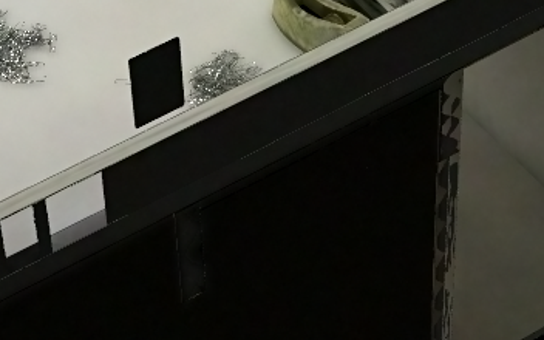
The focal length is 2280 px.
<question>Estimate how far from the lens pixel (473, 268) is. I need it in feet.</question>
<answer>Around 12.3 ft</answer>
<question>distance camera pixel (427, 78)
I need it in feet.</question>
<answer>Around 10.1 ft</answer>
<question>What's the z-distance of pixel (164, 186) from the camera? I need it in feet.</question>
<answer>Around 9.5 ft</answer>
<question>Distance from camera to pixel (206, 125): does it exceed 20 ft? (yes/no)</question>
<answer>No</answer>
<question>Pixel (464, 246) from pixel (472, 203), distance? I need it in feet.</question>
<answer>Around 0.3 ft</answer>
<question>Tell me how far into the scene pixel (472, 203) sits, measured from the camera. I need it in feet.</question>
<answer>Around 12.7 ft</answer>
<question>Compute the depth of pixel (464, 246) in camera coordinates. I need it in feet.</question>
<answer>Around 12.4 ft</answer>
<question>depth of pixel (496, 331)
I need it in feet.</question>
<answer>Around 12.0 ft</answer>
